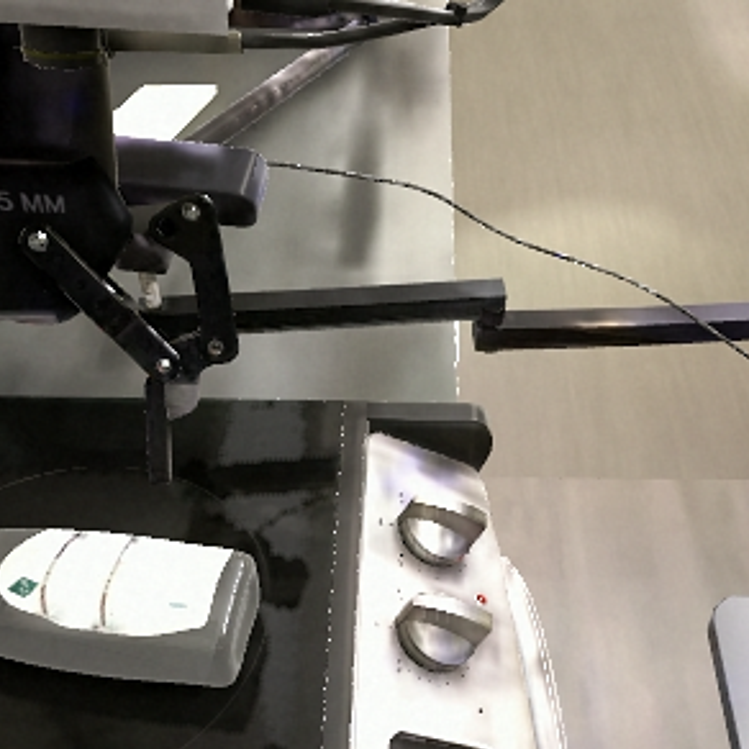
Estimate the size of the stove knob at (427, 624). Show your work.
Real size ~ 5.3 cm
Opposite edges: (400, 611), (475, 648)
Apparent size = sqrt((475 - 400)**2 + (648 - 611)**2) = 84 px
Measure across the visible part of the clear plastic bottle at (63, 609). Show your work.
Real size ~ 7.6 cm
Opposite edges: (57, 669), (72, 531)
Apparent size = sqrt((72 - 57)**2 + (669 - 531)**2) = 139 px
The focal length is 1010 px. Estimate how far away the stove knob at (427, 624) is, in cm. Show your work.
Distance from the camera = focal length * real size / apparent size = 1010 * 5.3 / 84 = 63.7 cm
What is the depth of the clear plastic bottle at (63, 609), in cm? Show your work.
Distance from the camera = focal length * real size / apparent size = 1010 * 7.6 / 139 = 55.2 cm
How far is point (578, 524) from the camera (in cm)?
185.9
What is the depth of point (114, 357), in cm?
75.3
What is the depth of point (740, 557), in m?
1.830
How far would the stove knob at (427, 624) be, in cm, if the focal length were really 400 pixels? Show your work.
Distance from the camera = focal length * real size / apparent size = 400 * 5.3 / 84 = 25.2 cm
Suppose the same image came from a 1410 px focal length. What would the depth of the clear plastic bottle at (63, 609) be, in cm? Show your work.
Distance from the camera = focal length * real size / apparent size = 1410 * 7.6 / 139 = 77.1 cm
